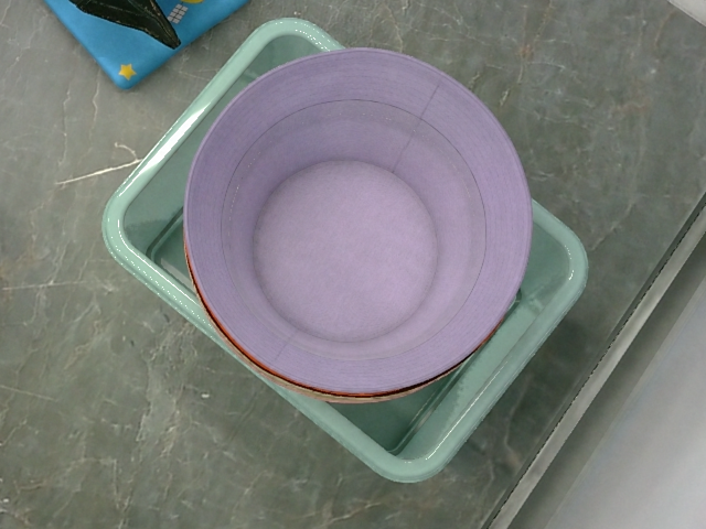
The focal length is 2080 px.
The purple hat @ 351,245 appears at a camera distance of 149 centimeters.
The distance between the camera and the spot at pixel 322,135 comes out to 146 centimeters.
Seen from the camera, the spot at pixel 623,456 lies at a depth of 150 centimeters.
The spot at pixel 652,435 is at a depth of 144 centimeters.
